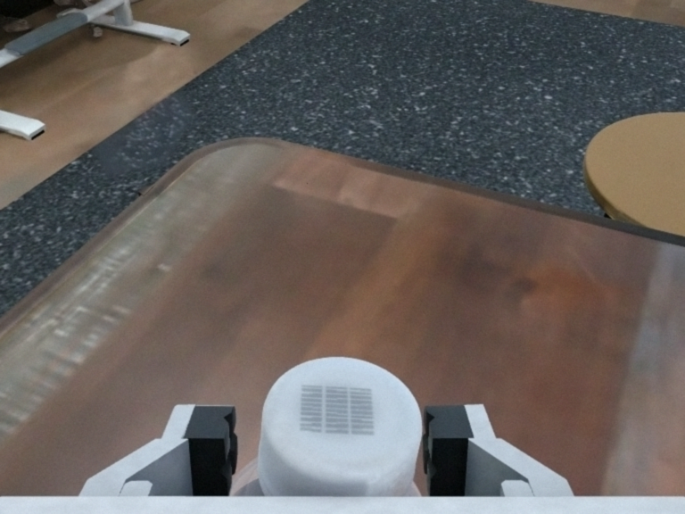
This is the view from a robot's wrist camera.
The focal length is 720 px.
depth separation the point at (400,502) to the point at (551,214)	13 inches
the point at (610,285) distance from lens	16 inches
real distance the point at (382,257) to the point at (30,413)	8 inches
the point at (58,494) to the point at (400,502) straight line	9 inches
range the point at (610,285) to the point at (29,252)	54 inches
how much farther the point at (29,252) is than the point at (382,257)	42 inches
